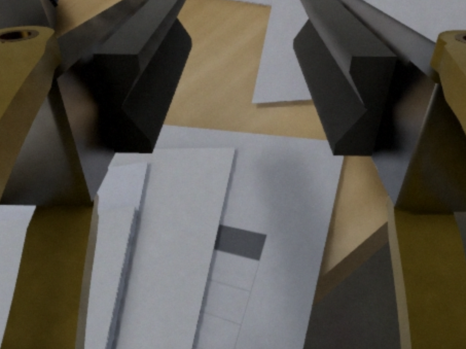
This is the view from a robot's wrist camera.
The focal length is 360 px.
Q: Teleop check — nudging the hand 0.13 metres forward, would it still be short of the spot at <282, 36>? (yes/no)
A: No.
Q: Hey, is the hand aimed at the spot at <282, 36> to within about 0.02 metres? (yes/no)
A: No.
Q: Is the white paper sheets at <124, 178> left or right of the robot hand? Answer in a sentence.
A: With respect to the fingers, the white paper sheets at <124, 178> are located on the left.
